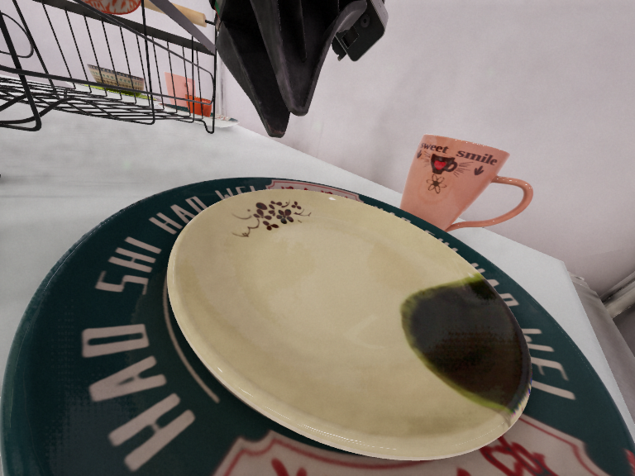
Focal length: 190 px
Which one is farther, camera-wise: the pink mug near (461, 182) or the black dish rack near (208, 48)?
black dish rack
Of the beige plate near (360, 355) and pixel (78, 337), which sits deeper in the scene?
beige plate near (360, 355)
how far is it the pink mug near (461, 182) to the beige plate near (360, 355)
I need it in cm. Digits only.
16.2
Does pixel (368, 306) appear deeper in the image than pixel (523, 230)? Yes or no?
no
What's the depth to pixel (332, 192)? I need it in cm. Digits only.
18.4
